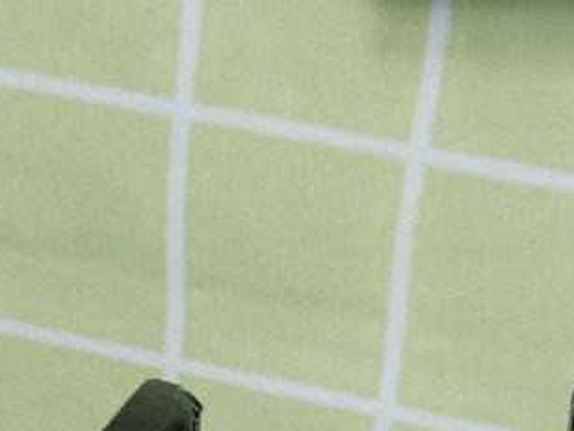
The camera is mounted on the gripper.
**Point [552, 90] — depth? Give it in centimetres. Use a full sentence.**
The depth of point [552, 90] is 18.9 cm.

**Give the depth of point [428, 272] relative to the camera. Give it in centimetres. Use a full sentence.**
The distance from the camera to point [428, 272] is 20.6 cm.

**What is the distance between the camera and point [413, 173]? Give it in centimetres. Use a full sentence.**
Point [413, 173] sits 20.1 cm from the camera.

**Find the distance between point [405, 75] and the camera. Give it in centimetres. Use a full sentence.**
The distance from the camera to point [405, 75] comes out to 19.5 cm.

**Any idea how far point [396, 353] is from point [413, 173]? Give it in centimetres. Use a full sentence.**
Point [396, 353] and point [413, 173] are 3.3 cm apart.

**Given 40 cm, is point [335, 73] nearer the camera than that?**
Yes.

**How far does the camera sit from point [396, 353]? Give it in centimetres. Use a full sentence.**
Point [396, 353] is at a depth of 21.4 cm.

